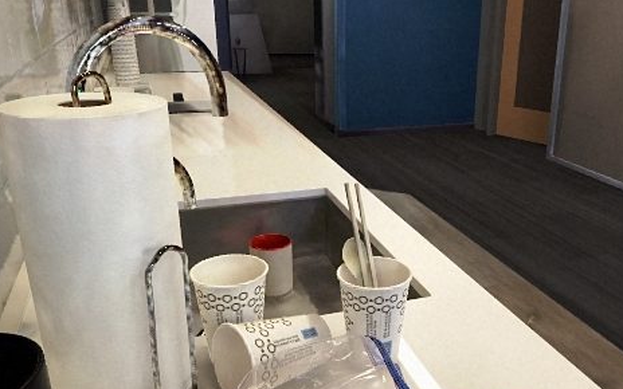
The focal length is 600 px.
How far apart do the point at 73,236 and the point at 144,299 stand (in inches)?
3.26

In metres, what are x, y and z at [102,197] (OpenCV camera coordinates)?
(-0.167, 0.003, 0.515)

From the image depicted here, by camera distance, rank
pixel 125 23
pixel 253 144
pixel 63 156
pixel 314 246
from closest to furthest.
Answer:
pixel 63 156 → pixel 125 23 → pixel 314 246 → pixel 253 144

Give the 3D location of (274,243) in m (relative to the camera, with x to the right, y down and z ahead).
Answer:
(-0.074, 0.104, 1.285)

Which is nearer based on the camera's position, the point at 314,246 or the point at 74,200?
the point at 74,200

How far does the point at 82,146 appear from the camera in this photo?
499 mm

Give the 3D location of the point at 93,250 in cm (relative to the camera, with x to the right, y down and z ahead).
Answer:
(-17.9, 4.7, 52.5)

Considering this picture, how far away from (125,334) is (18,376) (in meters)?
0.275

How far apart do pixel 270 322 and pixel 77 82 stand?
0.314m

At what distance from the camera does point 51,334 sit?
1.842 feet

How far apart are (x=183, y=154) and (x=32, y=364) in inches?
57.14

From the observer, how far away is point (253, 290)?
693mm

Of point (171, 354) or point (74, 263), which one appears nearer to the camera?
point (74, 263)

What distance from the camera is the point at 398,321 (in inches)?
27.13

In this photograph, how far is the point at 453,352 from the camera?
2.414ft

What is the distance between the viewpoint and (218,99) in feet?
3.385

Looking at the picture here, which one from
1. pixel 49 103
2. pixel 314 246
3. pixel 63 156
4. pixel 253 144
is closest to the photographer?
pixel 63 156

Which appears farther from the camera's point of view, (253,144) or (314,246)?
(253,144)

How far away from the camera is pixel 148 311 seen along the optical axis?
1.776 ft

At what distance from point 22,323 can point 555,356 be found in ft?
1.969

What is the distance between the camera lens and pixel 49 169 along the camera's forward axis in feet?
1.652

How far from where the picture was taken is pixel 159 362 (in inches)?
22.82

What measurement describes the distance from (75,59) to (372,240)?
0.565 m
